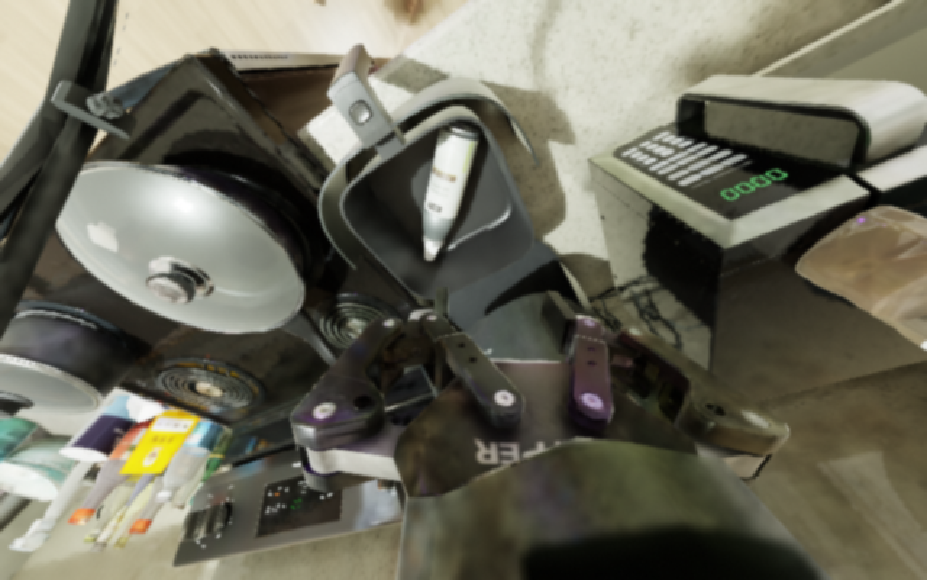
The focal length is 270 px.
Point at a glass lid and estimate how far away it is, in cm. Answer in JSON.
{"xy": [177, 229], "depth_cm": 31.0}
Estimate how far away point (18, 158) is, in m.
0.068
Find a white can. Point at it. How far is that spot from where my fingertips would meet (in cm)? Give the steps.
Where the fingertips would meet: at (495, 300), depth ≈ 17.6 cm
White can: at (464, 141), depth ≈ 34.6 cm
Forward = object depth - fingertip depth = 34.6 - 17.6 = 17.0 cm
Right of the fingertips ≈ -1.9 cm
Down from the fingertips ≈ -19.5 cm
Total distance = sqrt(forward^2 + right^2 + down^2) = sqrt(17.0^2 + (-1.9)^2 + (-19.5)^2) = 25.9 cm
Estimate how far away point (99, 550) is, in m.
0.716
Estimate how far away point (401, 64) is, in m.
0.343
